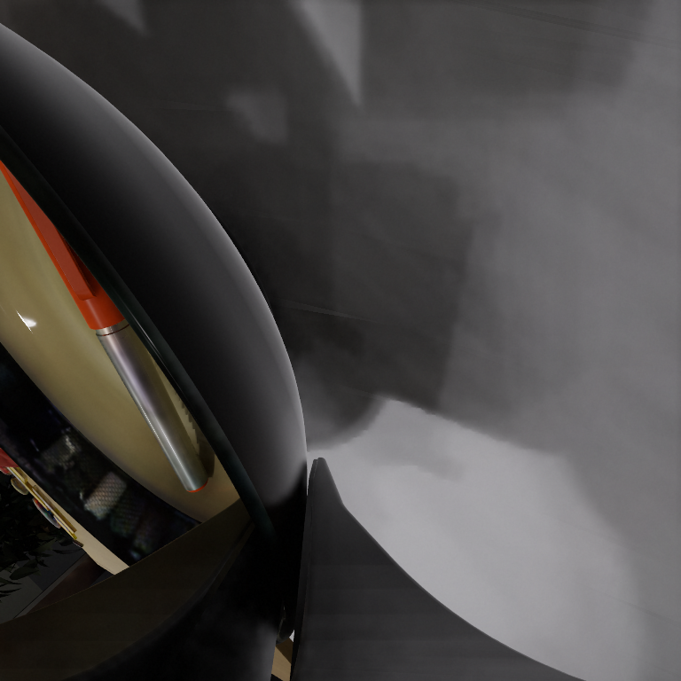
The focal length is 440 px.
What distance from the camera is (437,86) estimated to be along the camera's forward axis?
3.25 inches

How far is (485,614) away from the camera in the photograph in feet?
0.595

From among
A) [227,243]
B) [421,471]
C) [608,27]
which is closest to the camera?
[608,27]

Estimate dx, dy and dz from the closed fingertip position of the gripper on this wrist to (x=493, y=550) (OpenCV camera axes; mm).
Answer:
(63, 38, 34)

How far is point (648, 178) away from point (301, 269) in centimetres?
8.6

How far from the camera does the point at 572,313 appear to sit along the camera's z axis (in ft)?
0.300

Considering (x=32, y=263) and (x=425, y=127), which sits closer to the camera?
(x=425, y=127)

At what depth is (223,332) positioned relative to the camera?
0.216 ft

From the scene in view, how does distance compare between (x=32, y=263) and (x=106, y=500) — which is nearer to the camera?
(x=32, y=263)

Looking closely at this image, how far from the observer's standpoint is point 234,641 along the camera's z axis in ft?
0.197

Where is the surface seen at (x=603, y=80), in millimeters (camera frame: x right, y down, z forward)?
(41, -40, 68)

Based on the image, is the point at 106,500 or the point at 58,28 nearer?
the point at 58,28

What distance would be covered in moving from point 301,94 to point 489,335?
0.071 meters

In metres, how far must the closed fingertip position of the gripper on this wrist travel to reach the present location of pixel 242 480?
0.060

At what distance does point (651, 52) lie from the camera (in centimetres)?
6.4

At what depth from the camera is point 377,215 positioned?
0.106 m

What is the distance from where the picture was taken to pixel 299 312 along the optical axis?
5.64 inches

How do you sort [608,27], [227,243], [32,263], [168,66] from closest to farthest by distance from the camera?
[608,27], [227,243], [168,66], [32,263]

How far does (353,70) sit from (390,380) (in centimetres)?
8.3

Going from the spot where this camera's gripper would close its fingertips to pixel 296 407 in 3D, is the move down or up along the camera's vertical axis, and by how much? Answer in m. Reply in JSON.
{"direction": "up", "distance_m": 0.020}

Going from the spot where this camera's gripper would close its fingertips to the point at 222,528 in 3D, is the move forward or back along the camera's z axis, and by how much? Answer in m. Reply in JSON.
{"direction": "back", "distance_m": 0.051}

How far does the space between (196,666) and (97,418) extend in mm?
182

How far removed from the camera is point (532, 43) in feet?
0.233

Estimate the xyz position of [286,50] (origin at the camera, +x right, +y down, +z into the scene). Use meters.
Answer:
(-0.012, -0.063, 0.096)

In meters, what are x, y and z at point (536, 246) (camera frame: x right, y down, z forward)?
(0.039, -0.019, 0.088)

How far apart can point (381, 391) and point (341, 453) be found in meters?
0.048

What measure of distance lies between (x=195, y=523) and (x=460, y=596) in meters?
0.114
